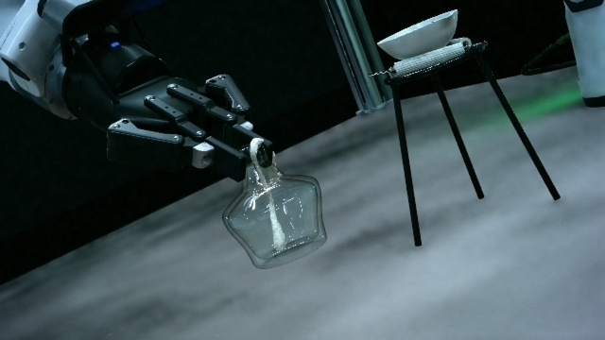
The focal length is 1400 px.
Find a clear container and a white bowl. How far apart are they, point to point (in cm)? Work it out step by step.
Clear container: pixel (276, 215), depth ≈ 103.3 cm
White bowl: pixel (393, 45), depth ≈ 106.0 cm
Difference in the image plane ≈ 15.5 cm
Depth difference = 106.0 - 103.3 = 2.7 cm
Distance = √(difference in the image plane² + depth difference²) = √(15.5² + 2.7²) = 15.7 cm
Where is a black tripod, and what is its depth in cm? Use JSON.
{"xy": [456, 59], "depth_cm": 104.3}
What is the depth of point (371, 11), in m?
1.993
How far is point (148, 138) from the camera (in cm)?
105.6
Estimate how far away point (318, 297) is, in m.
1.042
